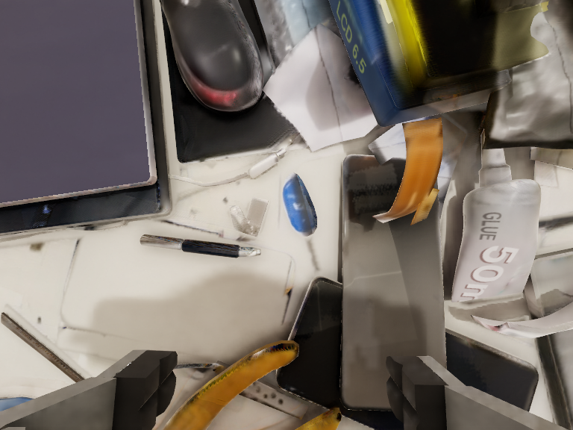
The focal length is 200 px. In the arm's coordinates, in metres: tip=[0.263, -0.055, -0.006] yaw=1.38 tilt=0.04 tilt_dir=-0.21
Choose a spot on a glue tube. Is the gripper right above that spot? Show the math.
Glue tube: pixel (507, 244)
Spot straight below the gripper: (284, 303)
Error right in the image: about 0.128 m
Error up in the image: about 0.046 m
Image right, in the arm's axes = (cos(yaw), sin(yaw)) = (cos(1.38), sin(1.38)) = (0.190, 0.982)
Image up, in the arm's axes = (-sin(yaw), cos(yaw)) = (-0.982, 0.190)
Move = error right * image right + error up * image up = 0.128 * (0.190, 0.982) + 0.046 * (-0.982, 0.190) = (-0.021, 0.134) m
New position = tip + move = (0.263, -0.055) + (-0.021, 0.134) = (0.242, 0.079) m
Length of the move = sqrt((-0.021)^2 + 0.134^2) = 0.136 m
Lined up (within 0.02 m)? 0.136 >= 0.02, so no
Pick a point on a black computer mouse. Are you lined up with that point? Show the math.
Black computer mouse: pixel (211, 69)
Spot straight below the gripper: (284, 303)
Error right in the image: about -0.047 m
Error up in the image: about 0.148 m
Image right, in the arm's axes = (cos(yaw), sin(yaw)) = (cos(1.38), sin(1.38)) = (0.190, 0.982)
Image up, in the arm's axes = (-sin(yaw), cos(yaw)) = (-0.982, 0.190)
Move = error right * image right + error up * image up = -0.047 * (0.190, 0.982) + 0.148 * (-0.982, 0.190) = (-0.154, -0.018) m
New position = tip + move = (0.263, -0.055) + (-0.154, -0.018) = (0.109, -0.073) m
Length of the move = sqrt((-0.154)^2 + (-0.018)^2) = 0.155 m
Lined up (within 0.02 m)? 0.155 >= 0.02, so no
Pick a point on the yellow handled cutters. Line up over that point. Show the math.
Yellow handled cutters: pixel (197, 418)
Spot straight below the gripper: (284, 303)
Error right in the image: about -0.053 m
Error up in the image: about -0.065 m
Image right, in the arm's axes = (cos(yaw), sin(yaw)) = (cos(1.38), sin(1.38)) = (0.190, 0.982)
Image up, in the arm's axes = (-sin(yaw), cos(yaw)) = (-0.982, 0.190)
Move = error right * image right + error up * image up = -0.053 * (0.190, 0.982) + (-0.065) * (-0.982, 0.190) = (0.054, -0.064) m
New position = tip + move = (0.263, -0.055) + (0.054, -0.064) = (0.317, -0.119) m
Length of the move = sqrt(0.054^2 + (-0.064)^2) = 0.084 m
Lined up before the move (within 0.02 m)? 0.084 >= 0.02, so no
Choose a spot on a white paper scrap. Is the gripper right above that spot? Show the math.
White paper scrap: pixel (343, 105)
Spot straight below the gripper: (284, 303)
Error right in the image: about 0.038 m
Error up in the image: about 0.136 m
Image right, in the arm's axes = (cos(yaw), sin(yaw)) = (cos(1.38), sin(1.38)) = (0.190, 0.982)
Image up, in the arm's axes = (-sin(yaw), cos(yaw)) = (-0.982, 0.190)
Move = error right * image right + error up * image up = 0.038 * (0.190, 0.982) + 0.136 * (-0.982, 0.190) = (-0.126, 0.063) m
New position = tip + move = (0.263, -0.055) + (-0.126, 0.063) = (0.137, 0.008) m
Length of the move = sqrt((-0.126)^2 + 0.063^2) = 0.141 m
Lined up (within 0.02 m)? 0.141 >= 0.02, so no
